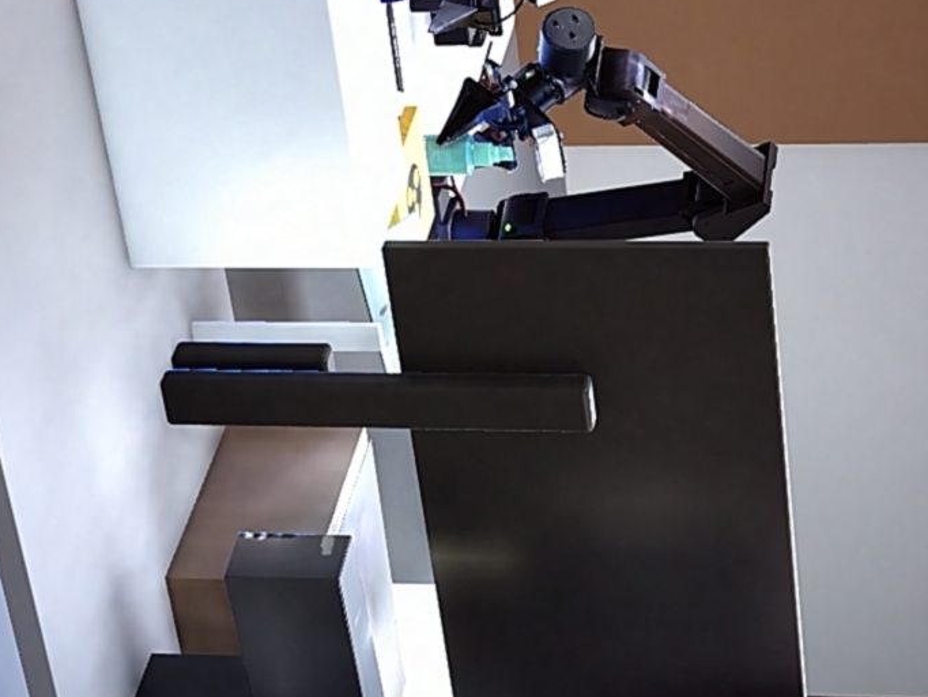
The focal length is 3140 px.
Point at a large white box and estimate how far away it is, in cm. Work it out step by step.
Pixel: (234, 121)
Edge pixels: (110, 163), (395, 114)
Apparent span = √((395 - 110)² + (163 - 114)²) = 289 px
Actual span ≈ 25.5 cm
Distance = focal length · actual span / apparent span = 3140 · 25.5 / 289 = 277.1 cm
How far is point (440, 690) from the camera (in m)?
3.973
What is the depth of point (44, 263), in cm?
253.3
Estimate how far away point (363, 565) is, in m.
3.005
